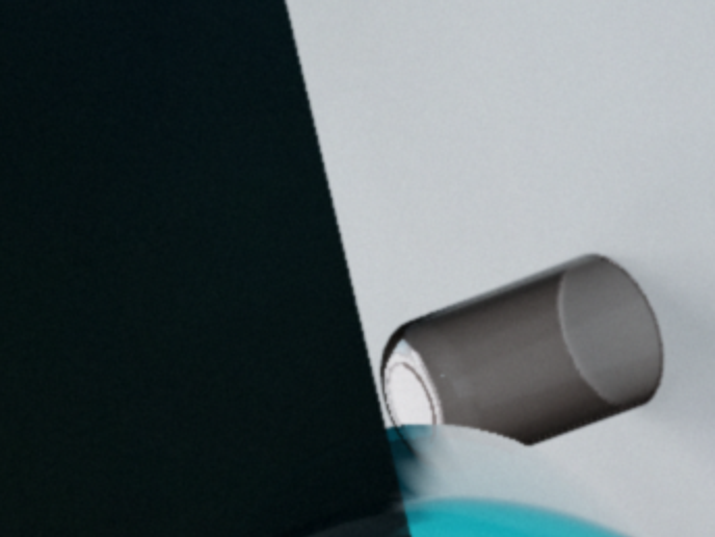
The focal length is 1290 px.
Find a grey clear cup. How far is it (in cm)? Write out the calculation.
Location: (491, 346)
Endpoints: (388, 412), (654, 314)
Apparent size = √((654 - 388)² + (412 - 314)²) = 283 px
True size ≈ 11.6 cm
Depth = focal length · true size / apparent size = 1290 · 11.6 / 283 = 52.9 cm
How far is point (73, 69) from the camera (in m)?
1.763
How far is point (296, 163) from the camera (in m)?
1.935
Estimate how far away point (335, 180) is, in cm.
75.1
